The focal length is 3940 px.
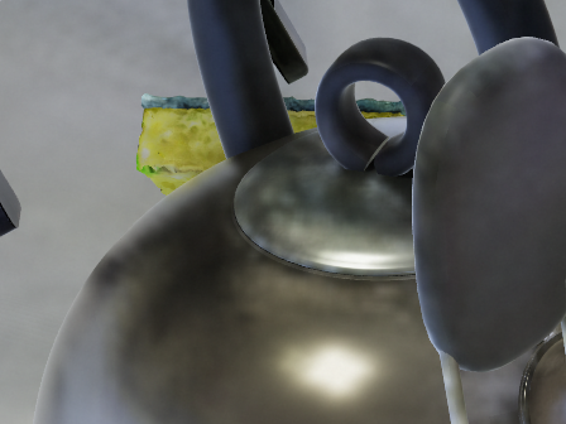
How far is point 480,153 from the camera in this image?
63.8cm

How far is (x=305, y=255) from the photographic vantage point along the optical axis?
0.919m

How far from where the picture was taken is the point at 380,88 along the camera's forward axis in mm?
1208

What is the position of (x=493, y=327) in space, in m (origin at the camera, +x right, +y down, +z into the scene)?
(0.035, 0.019, 0.654)

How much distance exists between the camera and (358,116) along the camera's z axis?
944mm

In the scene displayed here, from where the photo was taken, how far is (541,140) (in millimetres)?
650

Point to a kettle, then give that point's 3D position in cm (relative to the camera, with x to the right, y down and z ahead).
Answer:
(325, 222), at (1.0, 0.3, 92.3)

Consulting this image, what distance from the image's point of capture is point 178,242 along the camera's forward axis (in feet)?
3.094

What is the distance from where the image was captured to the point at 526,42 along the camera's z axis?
2.113ft

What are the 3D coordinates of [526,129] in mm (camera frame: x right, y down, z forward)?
(40, -14, 646)

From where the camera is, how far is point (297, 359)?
902mm

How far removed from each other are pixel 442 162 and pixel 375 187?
11.70 inches
